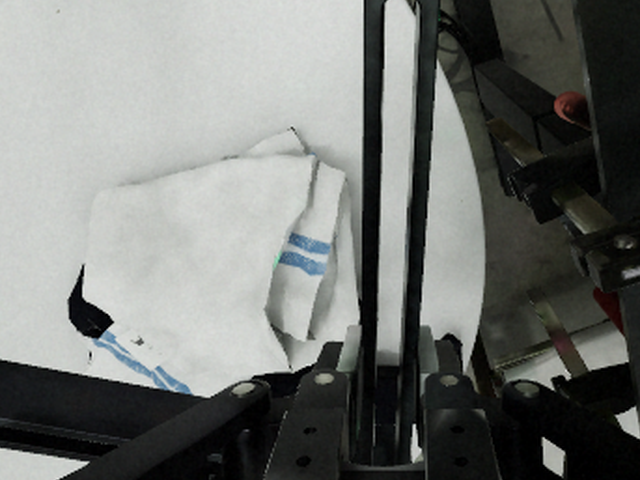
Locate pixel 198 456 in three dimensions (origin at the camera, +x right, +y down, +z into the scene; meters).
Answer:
(-0.022, 0.041, 0.108)

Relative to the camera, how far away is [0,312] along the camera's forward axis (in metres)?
0.494

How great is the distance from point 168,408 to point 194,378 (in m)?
0.229

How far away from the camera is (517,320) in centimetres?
131.6

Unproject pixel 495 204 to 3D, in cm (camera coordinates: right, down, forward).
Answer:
(45.3, -9.6, 113.8)

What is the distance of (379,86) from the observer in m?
0.107

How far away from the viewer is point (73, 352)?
511mm

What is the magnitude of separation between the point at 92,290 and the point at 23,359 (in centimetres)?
18.6

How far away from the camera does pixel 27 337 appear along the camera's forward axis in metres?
0.506

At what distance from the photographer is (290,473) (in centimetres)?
8.7

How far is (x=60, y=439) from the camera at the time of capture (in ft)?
0.756

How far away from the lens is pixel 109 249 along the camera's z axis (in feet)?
1.233

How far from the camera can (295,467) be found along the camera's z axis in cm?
8.9

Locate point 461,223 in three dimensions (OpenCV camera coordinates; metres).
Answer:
(0.125, -0.017, 0.394)
